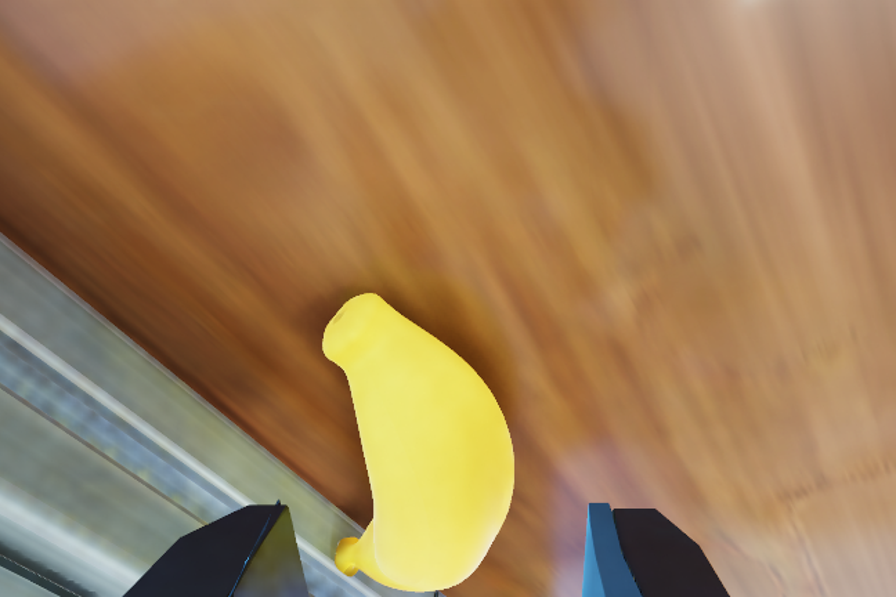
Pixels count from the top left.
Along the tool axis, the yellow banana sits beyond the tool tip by 1.3 centimeters.
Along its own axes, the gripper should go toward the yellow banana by 0.1 centimeters right and 0.3 centimeters up.
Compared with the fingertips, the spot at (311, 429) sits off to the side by 3.4 centimeters left.
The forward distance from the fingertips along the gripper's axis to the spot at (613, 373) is 3.6 centimeters.
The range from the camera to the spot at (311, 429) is 13.1 centimeters.
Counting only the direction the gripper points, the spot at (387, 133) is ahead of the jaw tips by 2.5 centimeters.
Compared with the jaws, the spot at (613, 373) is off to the right.
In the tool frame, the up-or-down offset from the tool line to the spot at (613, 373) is 1.3 centimeters up.
